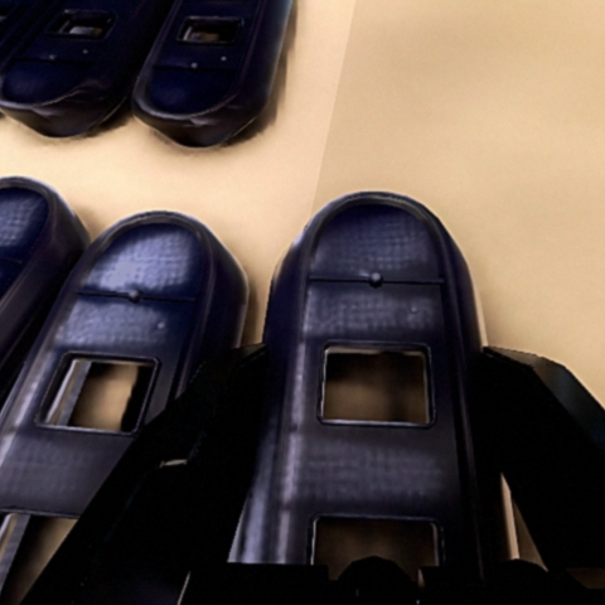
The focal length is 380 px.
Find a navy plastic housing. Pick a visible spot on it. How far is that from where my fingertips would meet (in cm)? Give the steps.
Where the fingertips would meet: pixel (372, 351), depth ~ 10.7 cm
Navy plastic housing: pixel (184, 90), depth ~ 15.5 cm
Forward = object depth - fingertip depth = 15.5 - 10.7 = 4.8 cm
Right of the fingertips ~ -7.2 cm
Down from the fingertips ~ -10.0 cm
Total distance = sqrt(forward**2 + right**2 + down**2) = sqrt(4.8**2 + (-7.2)**2 + (-10.0)**2) = 13.2 cm
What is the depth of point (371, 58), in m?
0.192
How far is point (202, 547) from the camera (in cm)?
6.1
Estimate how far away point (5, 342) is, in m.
0.109
